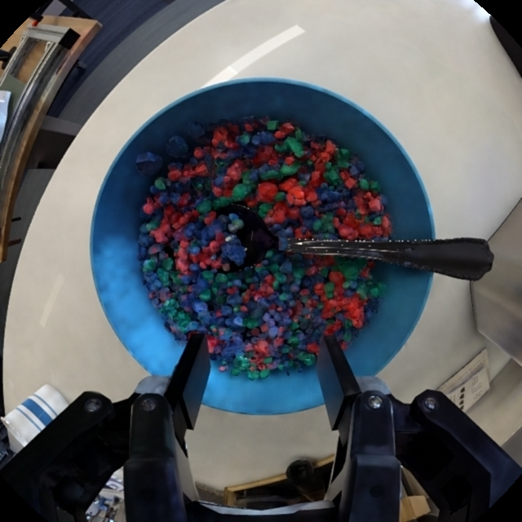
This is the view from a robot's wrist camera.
Q1. What is the forward (approach-axis) distance from the jaw tips to the point at (188, 298)?
(1) 398 mm
(2) 82 mm
(3) 38 mm
(4) 181 mm
A1. 3

Q2. tell me up or down in the wrist image to point at the printed papers @ (470, 393)
(1) up
(2) down
A2. 2

Q3. What's the lateral misalignment of the printed papers @ (470, 393) relative to the jaws?
(1) right: 298 mm
(2) left: 298 mm
A3. 1

Q4. Gripper aimed at the point at (342, 276), within 20 mm?
(1) Yes
(2) No
A4. 2

Q5. How far ahead of your fingertips is the printed papers @ (470, 393), counting only the way the gripper faces?
(1) 50 mm
(2) 100 mm
A5. 1

